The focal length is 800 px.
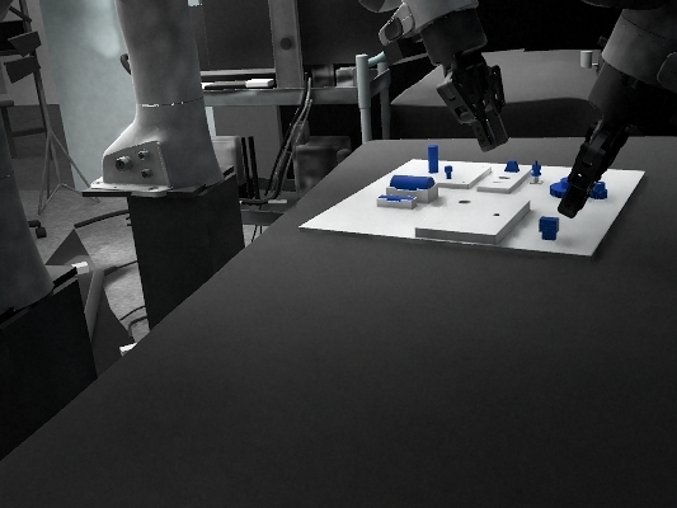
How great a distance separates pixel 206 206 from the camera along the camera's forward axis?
1.308 meters

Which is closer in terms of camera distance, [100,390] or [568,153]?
[100,390]

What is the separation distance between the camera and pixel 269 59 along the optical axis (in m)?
2.242

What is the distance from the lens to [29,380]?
35.02 inches

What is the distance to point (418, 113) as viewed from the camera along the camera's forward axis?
2.170 m

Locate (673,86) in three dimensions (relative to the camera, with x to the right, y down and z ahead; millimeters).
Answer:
(335, -167, 792)

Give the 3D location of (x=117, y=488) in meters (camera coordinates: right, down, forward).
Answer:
(-0.154, 0.164, 0.560)

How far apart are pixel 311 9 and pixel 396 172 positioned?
1.024 metres

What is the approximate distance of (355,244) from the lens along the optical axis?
1007 millimetres

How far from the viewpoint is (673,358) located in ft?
2.201

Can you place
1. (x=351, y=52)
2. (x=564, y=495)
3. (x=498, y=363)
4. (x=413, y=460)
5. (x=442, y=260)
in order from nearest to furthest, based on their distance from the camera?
(x=564, y=495), (x=413, y=460), (x=498, y=363), (x=442, y=260), (x=351, y=52)

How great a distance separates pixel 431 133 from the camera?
2.177 m

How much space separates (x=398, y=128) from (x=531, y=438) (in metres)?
1.692

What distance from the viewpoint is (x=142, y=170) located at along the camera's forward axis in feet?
4.273

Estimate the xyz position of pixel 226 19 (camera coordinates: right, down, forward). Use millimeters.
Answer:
(-312, -654, 2231)

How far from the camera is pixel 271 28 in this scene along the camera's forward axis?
2167 mm

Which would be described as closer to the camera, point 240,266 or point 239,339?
point 239,339

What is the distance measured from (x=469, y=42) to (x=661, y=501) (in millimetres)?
638

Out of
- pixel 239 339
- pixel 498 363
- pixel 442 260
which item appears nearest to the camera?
pixel 498 363

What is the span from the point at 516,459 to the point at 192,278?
2.915 feet

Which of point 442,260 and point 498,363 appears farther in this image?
point 442,260

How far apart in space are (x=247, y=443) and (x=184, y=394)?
0.337 feet

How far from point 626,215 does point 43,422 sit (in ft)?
2.499
